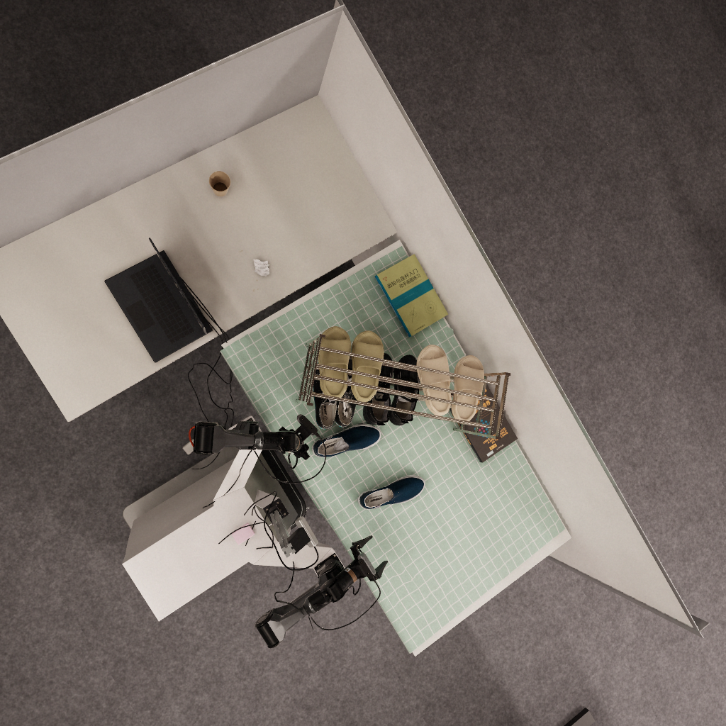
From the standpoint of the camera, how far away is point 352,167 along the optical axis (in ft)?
7.61

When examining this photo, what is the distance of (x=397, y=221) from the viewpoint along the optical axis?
2301 millimetres

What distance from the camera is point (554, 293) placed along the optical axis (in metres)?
3.33

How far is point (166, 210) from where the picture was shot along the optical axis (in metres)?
2.15

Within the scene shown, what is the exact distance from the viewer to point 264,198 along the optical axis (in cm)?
223.5

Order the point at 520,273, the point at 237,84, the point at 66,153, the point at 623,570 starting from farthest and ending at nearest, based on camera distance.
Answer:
the point at 520,273 → the point at 623,570 → the point at 237,84 → the point at 66,153

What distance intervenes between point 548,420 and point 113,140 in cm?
169.2

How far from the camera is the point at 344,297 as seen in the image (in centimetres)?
226.4

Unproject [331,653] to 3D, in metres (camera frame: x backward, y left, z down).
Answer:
(-2.939, 0.158, 1.456)

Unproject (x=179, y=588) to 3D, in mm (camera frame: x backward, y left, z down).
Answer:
(-2162, 676, 830)

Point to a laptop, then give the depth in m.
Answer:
(158, 305), 2.111 m

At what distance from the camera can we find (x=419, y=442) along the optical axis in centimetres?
229.7

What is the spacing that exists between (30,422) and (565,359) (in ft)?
9.07

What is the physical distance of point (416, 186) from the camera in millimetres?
2002

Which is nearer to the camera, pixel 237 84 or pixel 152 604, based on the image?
pixel 237 84

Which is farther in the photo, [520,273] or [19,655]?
[520,273]

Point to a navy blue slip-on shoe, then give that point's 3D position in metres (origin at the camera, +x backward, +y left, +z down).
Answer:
(368, 436), at (-2.198, -0.020, 0.275)

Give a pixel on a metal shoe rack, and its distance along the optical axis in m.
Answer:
[317, 339], 1.891 m

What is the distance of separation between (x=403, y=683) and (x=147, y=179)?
2670mm

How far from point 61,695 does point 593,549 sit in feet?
8.00
